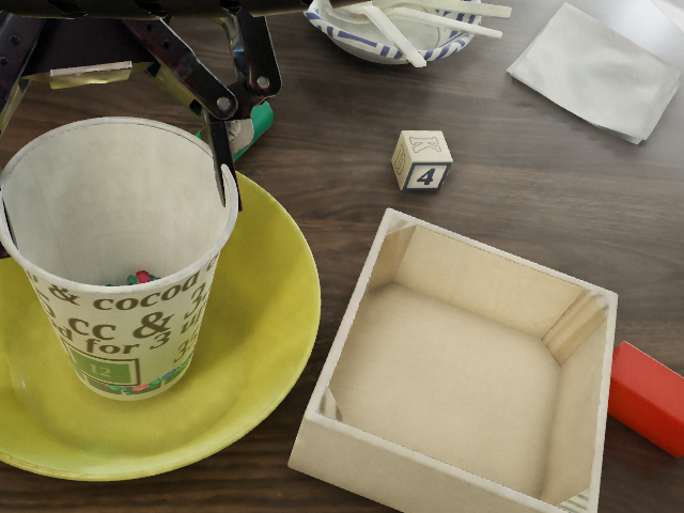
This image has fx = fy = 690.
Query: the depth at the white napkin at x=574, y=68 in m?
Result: Its depth is about 0.568 m.
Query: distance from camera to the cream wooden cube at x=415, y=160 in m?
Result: 0.444 m or so.
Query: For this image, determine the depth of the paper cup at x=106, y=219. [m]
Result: I'd estimate 0.321 m.
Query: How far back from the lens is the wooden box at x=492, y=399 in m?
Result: I'd estimate 0.381 m.
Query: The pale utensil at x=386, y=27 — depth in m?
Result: I'd say 0.508 m.
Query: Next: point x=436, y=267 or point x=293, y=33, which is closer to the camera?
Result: Going with point x=436, y=267.
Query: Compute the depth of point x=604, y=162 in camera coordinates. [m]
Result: Point x=604, y=162 sits about 0.522 m away.
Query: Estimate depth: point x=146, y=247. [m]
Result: Looks like 0.340 m.
